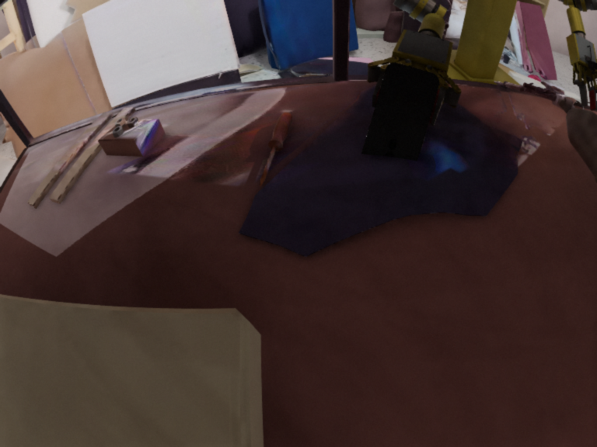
In the real scene, the dark blue cloth @ (293, 208) and the screwdriver @ (281, 131) are separated by 13.5 cm, point to point.
In the real scene, the wooden batten @ (58, 166) and the dark narrow post @ (26, 140) are separated by 30.6 cm, point to point.
In the real scene, the black smartphone @ (407, 98) and the spot at (445, 19) are separated by 173.8 cm, point to point.
In the real scene, the spot at (64, 196) and the spot at (479, 120) are separated by 76.2 cm, point to point.
